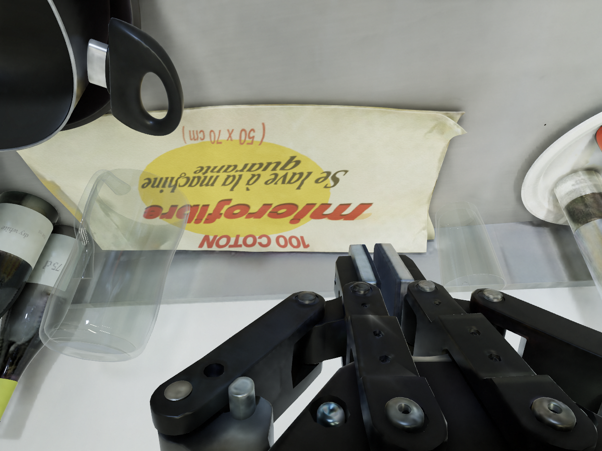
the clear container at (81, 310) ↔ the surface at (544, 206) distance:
57 centimetres
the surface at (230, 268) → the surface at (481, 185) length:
39 centimetres
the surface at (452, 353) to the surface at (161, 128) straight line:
26 centimetres
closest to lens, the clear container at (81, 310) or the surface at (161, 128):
the surface at (161, 128)
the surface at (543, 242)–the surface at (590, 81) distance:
24 centimetres
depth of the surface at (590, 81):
36 centimetres
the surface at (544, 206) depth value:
50 centimetres
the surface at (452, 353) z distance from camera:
9 centimetres
